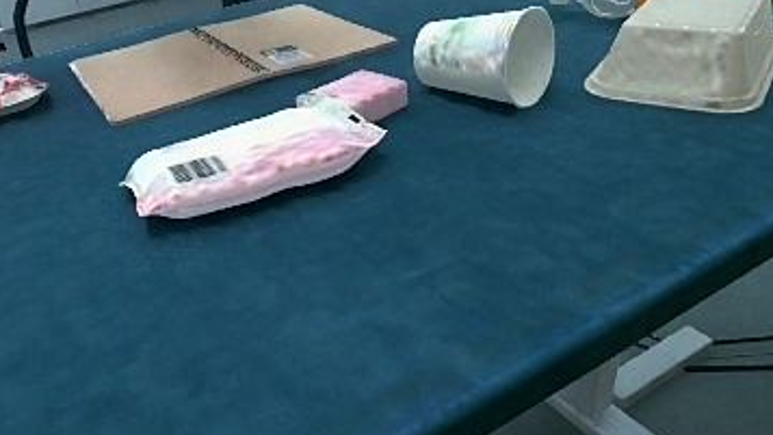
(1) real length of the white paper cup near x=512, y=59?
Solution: 111 mm end to end.
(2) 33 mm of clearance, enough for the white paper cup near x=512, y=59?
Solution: no
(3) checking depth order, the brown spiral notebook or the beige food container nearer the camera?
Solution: The beige food container, I think.
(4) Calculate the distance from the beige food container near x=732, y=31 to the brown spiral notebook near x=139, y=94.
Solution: ~485 mm
